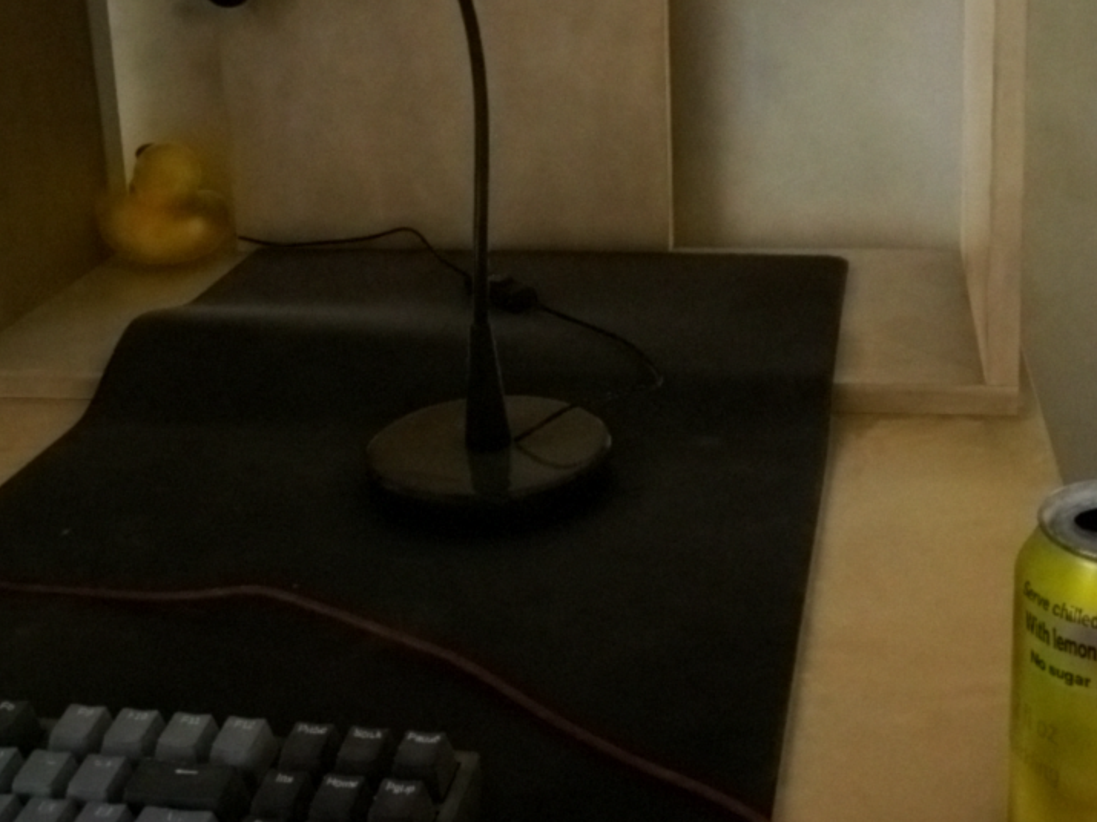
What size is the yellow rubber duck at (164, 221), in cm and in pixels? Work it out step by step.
Actual span ≈ 7.6 cm
Endpoints: (142, 262), (197, 161)
Apparent span = √((197 − 142)² + (262 − 161)²) = 115 px
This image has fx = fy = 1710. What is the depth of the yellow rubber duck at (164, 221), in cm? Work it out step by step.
Distance from the camera = focal length × actual span / apparent span = 1710 × 7.6 / 115 = 113.0 cm
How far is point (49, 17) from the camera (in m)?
1.088
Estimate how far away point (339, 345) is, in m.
0.959
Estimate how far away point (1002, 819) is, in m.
0.574
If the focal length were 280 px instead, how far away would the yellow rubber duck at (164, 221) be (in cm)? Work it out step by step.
Distance from the camera = focal length × actual span / apparent span = 280 × 7.6 / 115 = 18.5 cm
